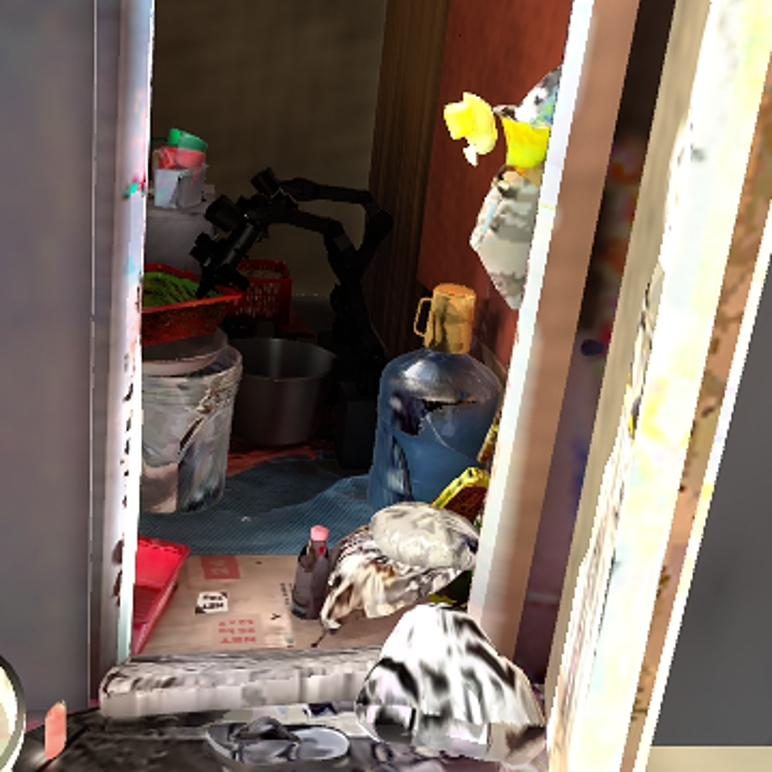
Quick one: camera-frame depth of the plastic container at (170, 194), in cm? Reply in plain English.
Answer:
Seen from the camera, the plastic container at (170, 194) lies at a depth of 241 cm.
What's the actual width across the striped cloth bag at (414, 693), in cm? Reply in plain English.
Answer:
The span of the striped cloth bag at (414, 693) from edge to edge is 24 cm.
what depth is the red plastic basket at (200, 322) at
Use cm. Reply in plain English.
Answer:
The estimated depth of the red plastic basket at (200, 322) from the camera is 224 cm.
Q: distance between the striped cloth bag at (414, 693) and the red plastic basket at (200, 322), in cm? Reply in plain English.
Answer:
The straight-line distance between the striped cloth bag at (414, 693) and the red plastic basket at (200, 322) is 101 cm.
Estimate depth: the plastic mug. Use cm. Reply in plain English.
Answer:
Seen from the camera, the plastic mug lies at a depth of 217 cm.
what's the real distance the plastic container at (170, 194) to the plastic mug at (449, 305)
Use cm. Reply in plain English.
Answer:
The direct distance between the plastic container at (170, 194) and the plastic mug at (449, 305) works out to 71 cm.
